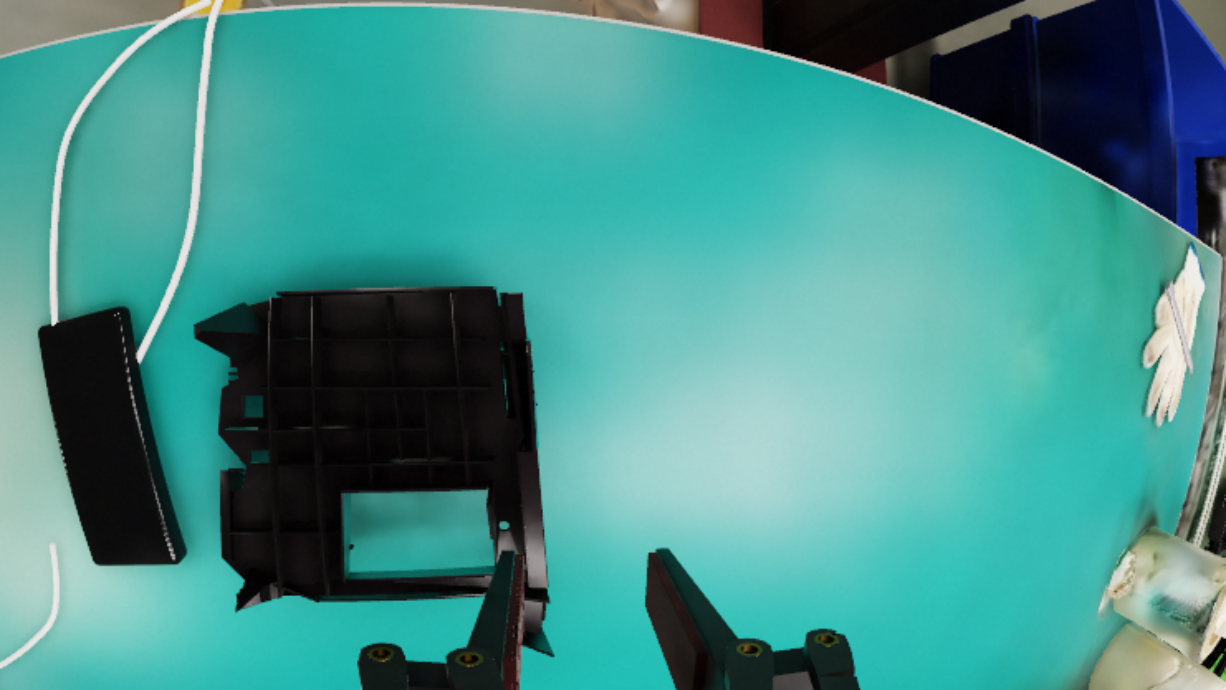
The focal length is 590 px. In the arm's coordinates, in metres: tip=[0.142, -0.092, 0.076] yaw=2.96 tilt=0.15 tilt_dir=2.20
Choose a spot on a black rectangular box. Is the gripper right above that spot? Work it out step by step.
Black rectangular box: pixel (108, 391)
Going straight down, the gripper lands at: (542, 460)
Gap right in the image ≈ -0.255 m
Gap up in the image ≈ 0.047 m
Image right, in the arm's axes = (cos(yaw), sin(yaw)) = (cos(2.96), sin(2.96)) = (-0.984, 0.181)
Image up, in the arm's axes = (-sin(yaw), cos(yaw)) = (-0.181, -0.984)
Move = gap right * image right + gap up * image up = -0.255 * (-0.984, 0.181) + 0.047 * (-0.181, -0.984) = (0.242, -0.092) m
Goal = tip + move = (0.142, -0.092) + (0.242, -0.092) = (0.384, -0.184) m
Length of the move = sqrt(0.242^2 + (-0.092)^2) = 0.259 m
Lined up (within 0.02 m)? 0.259 >= 0.02, so no
